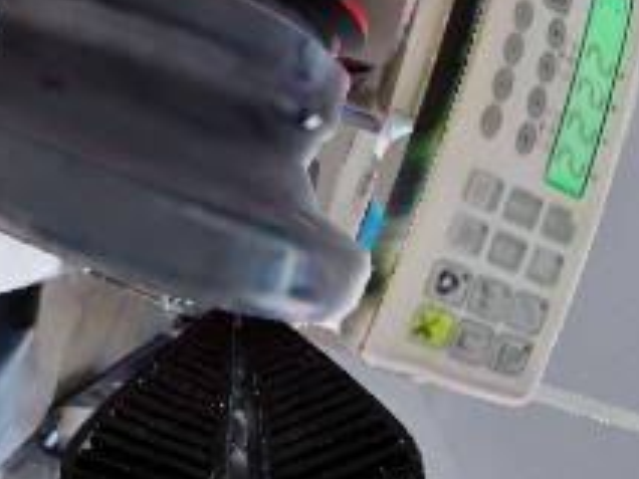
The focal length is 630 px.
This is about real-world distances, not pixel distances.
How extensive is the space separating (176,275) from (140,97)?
38 millimetres

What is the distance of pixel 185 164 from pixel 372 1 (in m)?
0.06

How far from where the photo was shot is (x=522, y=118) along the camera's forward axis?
0.19m

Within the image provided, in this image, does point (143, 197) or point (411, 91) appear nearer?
point (143, 197)

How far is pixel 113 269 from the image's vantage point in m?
0.10

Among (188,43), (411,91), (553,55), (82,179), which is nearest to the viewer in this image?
(82,179)

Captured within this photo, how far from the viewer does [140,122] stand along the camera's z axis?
113mm

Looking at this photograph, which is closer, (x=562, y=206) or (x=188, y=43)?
(x=188, y=43)

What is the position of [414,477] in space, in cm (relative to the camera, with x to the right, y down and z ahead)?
(1.6, 3.9, 9.7)

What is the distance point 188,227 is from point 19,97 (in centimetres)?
4.4

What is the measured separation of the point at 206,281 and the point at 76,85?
47 millimetres

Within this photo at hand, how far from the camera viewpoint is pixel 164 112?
117mm

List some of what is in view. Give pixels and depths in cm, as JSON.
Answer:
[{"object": "sewing machine hand wheel", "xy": [206, 49], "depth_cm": 11.5}]

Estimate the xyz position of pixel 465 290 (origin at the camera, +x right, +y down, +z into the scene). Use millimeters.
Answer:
(46, 17, 194)

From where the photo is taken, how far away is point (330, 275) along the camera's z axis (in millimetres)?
124

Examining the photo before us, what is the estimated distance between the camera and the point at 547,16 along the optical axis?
188 mm

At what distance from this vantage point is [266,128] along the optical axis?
0.13 m

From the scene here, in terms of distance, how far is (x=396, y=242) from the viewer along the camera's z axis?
7.61 inches
